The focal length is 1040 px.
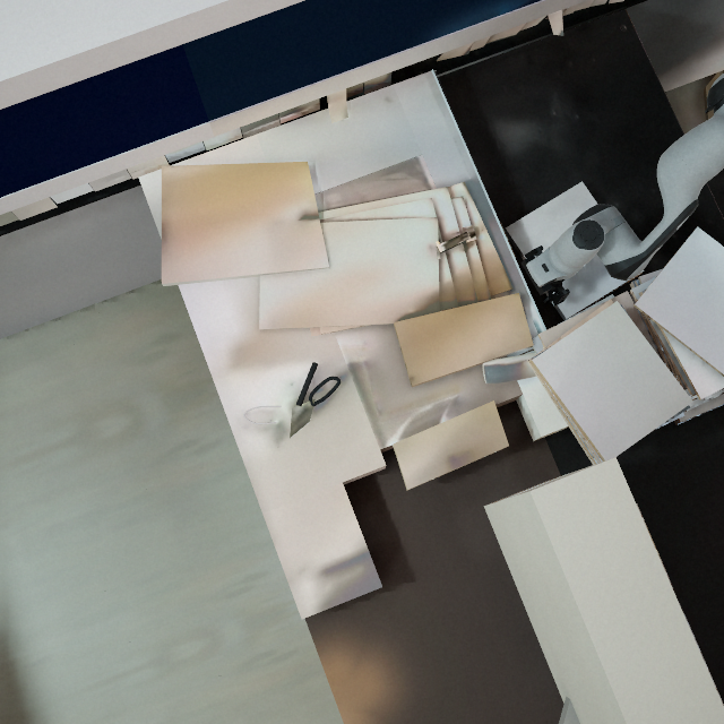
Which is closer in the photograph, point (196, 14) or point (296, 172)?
point (196, 14)

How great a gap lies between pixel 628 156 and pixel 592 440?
86.5 cm

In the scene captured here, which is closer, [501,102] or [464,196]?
[464,196]

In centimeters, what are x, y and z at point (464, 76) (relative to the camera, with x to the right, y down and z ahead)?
(27.1, -75.7, 275.9)

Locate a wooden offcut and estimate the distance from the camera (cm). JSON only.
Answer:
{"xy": [425, 337], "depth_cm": 249.7}

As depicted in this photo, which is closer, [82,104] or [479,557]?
[82,104]

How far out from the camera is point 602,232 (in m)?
2.303

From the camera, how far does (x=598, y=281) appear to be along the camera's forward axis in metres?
2.623

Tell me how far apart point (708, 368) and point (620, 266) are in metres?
0.302

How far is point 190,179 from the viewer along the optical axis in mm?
2565

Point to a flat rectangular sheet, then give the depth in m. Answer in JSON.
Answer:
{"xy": [391, 258], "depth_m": 2.537}

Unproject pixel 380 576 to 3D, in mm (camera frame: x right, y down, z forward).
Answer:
(45, 521, 2529)

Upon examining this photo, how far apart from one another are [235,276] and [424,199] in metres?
0.501

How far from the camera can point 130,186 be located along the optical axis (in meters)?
2.700

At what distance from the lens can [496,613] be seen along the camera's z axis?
2.515 meters

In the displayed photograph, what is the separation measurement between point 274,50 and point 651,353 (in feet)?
3.491

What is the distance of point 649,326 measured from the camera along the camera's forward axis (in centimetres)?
242.7

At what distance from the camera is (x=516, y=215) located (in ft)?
8.831

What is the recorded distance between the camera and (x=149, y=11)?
79.03 inches
